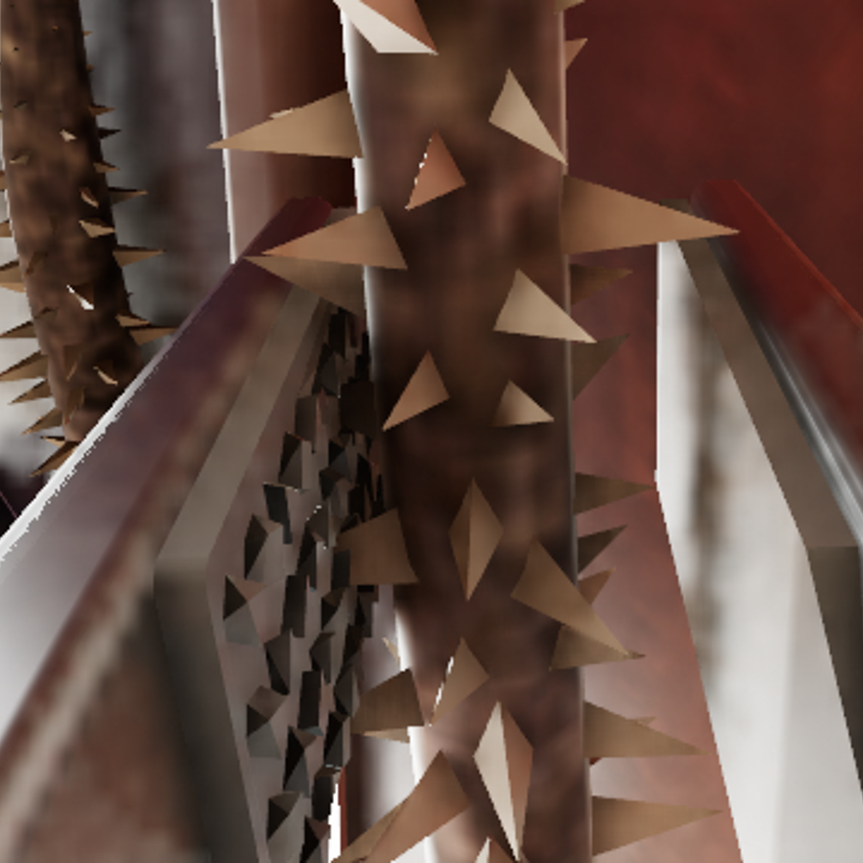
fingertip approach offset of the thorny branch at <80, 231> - 0.08 metres
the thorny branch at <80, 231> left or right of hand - left
